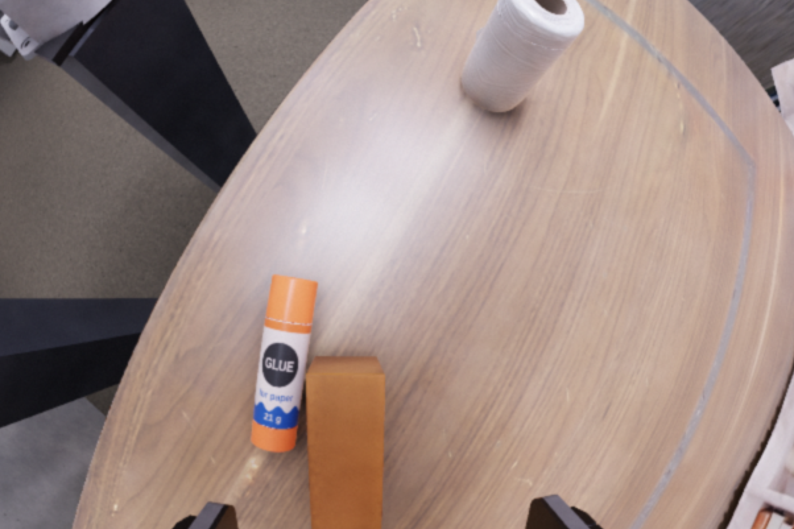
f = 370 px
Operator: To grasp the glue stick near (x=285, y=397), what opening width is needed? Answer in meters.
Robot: 0.027 m.
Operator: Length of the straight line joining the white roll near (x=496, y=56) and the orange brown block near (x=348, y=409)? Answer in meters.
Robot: 0.215 m.
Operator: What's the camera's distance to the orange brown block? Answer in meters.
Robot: 0.172 m.
